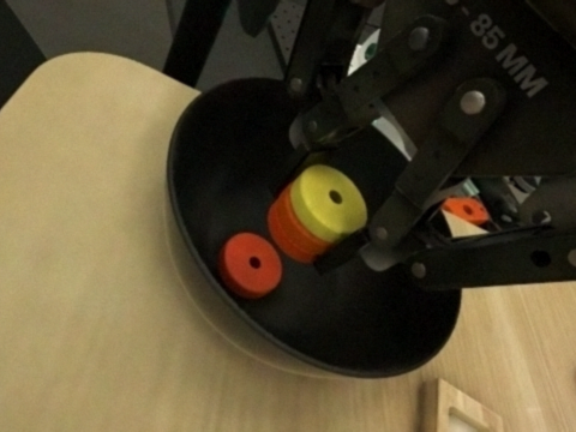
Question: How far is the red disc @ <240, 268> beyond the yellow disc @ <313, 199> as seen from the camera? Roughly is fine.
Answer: Roughly 4 centimeters.

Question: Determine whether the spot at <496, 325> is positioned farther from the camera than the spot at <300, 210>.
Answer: Yes.

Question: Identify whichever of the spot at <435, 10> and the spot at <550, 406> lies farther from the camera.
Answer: The spot at <550, 406>.

